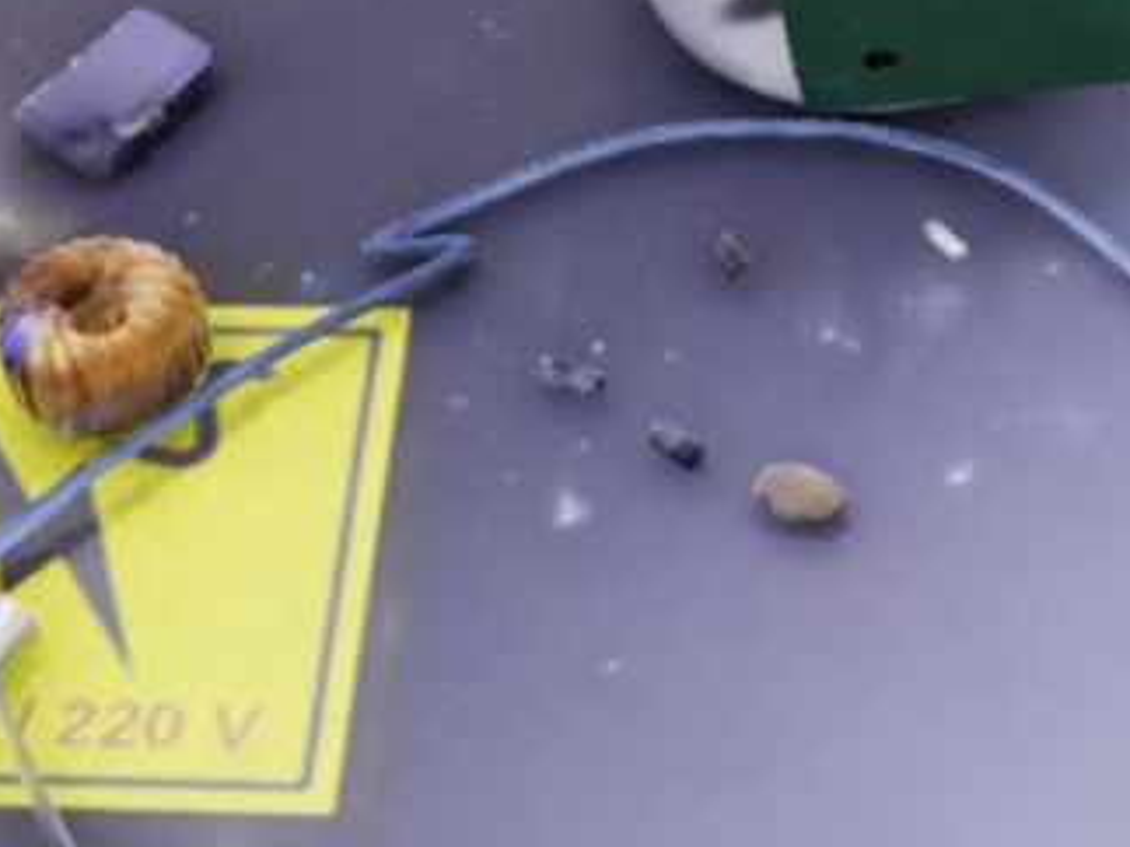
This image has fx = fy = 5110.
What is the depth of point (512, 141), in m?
0.808
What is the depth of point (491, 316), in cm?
78.3
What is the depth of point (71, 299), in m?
0.771
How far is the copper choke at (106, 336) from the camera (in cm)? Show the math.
Actual size ≈ 3.2 cm
Opposite edges: (0, 367), (205, 308)
Apparent size = sqrt((205 - 0)^2 + (367 - 308)^2) = 213 px
Distance = focal length * actual size / apparent size = 5110 * 3.2 / 213 = 76.8 cm
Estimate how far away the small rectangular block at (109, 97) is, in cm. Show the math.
Actual size ≈ 3.0 cm
Opposite edges: (50, 153), (181, 30)
Apparent size = sqrt((181 - 50)^2 + (153 - 30)^2) = 180 px
Distance = focal length * actual size / apparent size = 5110 * 3.0 / 180 = 85.2 cm
